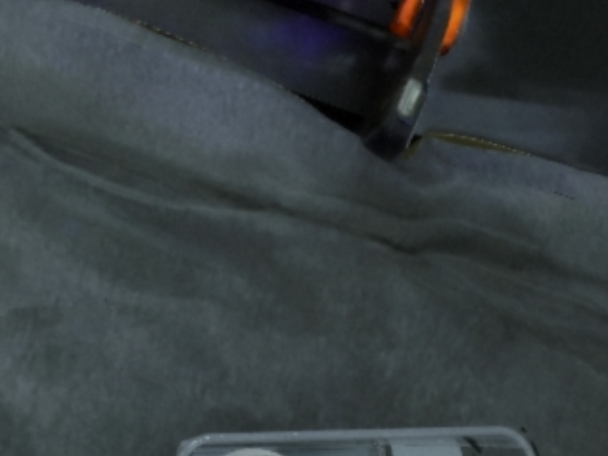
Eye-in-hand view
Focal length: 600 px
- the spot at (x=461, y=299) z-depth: 11in.
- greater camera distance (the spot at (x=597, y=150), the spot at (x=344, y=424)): The spot at (x=597, y=150).
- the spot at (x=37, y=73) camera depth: 9in.
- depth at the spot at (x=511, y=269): 12in.
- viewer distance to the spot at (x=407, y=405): 11in.
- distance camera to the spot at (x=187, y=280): 10in.
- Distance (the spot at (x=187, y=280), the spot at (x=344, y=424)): 3in.
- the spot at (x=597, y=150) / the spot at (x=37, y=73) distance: 11in.
